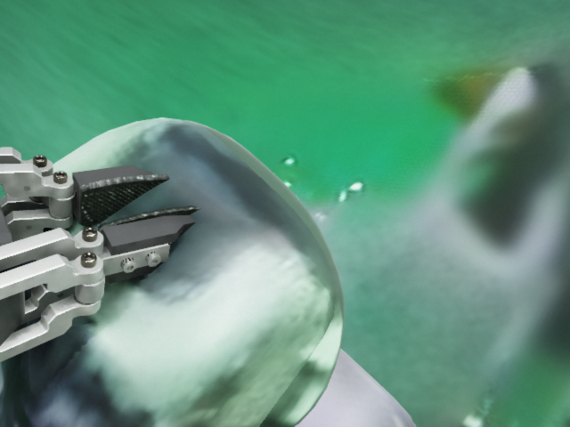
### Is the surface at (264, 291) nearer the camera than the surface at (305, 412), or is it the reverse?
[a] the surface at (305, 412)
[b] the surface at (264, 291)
b

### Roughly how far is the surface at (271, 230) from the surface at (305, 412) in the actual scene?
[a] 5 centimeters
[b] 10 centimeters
b

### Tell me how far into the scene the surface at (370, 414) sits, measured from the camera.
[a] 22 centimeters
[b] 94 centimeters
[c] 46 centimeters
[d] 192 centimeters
c

